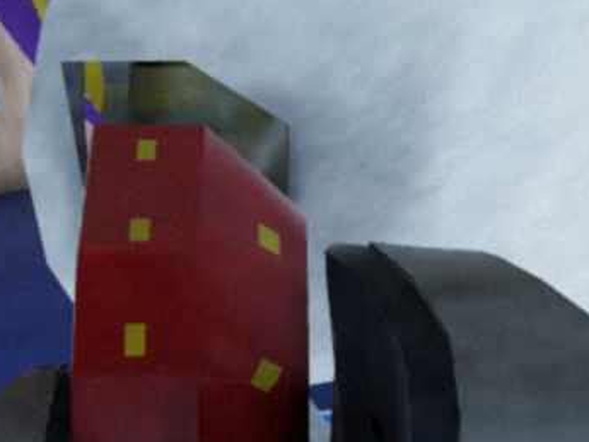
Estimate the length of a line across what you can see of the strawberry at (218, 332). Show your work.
Physical size ≈ 2.0 cm
Edge pixels: (73, 332), (308, 332)
Apparent size = 308 - 73 = 235 px
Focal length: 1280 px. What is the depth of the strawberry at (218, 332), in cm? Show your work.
Depth = focal length × physical size / apparent size = 1280 × 2.0 / 235 = 10.9 cm
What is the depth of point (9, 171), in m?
0.341
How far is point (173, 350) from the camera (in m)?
0.101
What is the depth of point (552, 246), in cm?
13.9
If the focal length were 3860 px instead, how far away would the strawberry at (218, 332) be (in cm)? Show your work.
Depth = focal length × physical size / apparent size = 3860 × 2.0 / 235 = 32.9 cm
